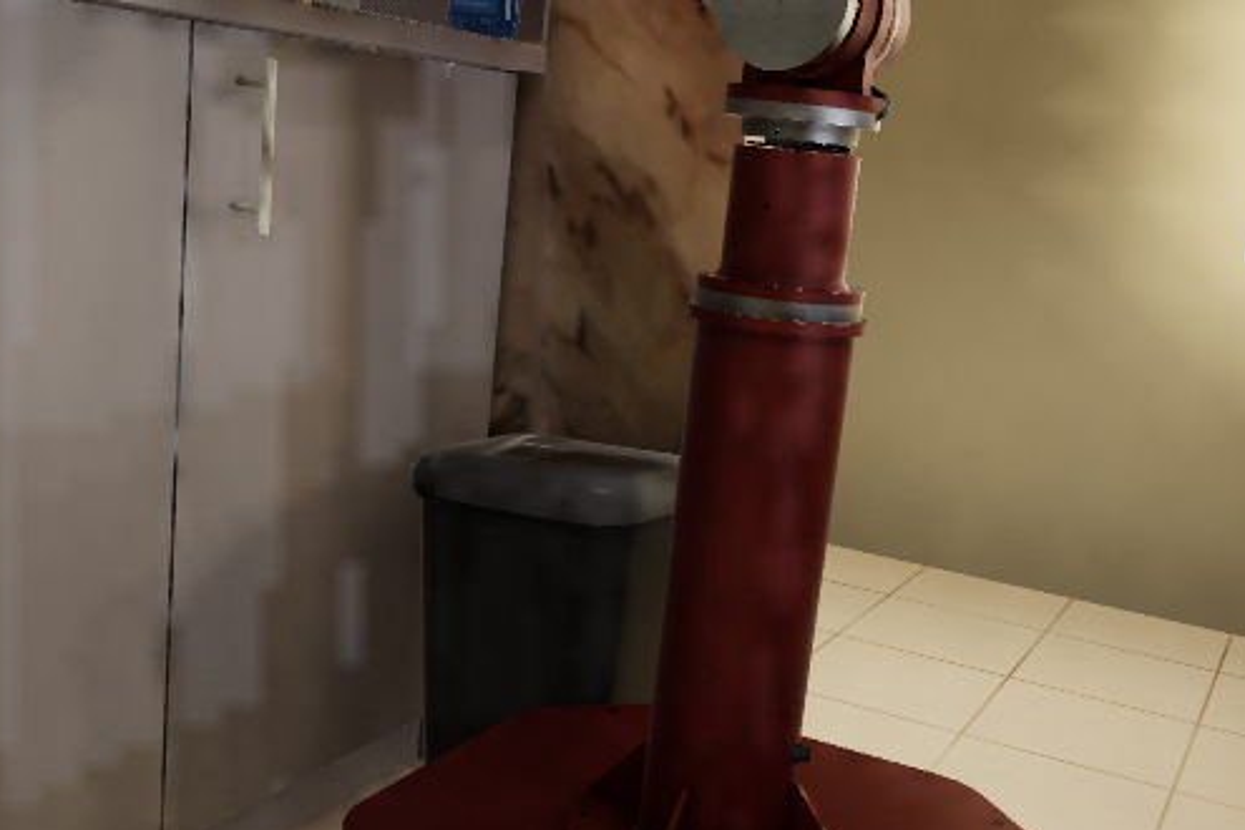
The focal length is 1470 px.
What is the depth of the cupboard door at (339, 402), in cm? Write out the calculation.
Physical size ~ 78.7 cm
Opposite edges: (326, 767), (353, 48)
Size in pixels = sqrt((353 - 326)**2 + (767 - 48)**2) = 720 px
Distance = focal length * physical size / size in pixels = 1470 * 78.7 / 720 = 160.7 cm
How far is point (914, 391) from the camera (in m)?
3.13
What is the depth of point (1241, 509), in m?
2.87
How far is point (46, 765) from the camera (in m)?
1.29
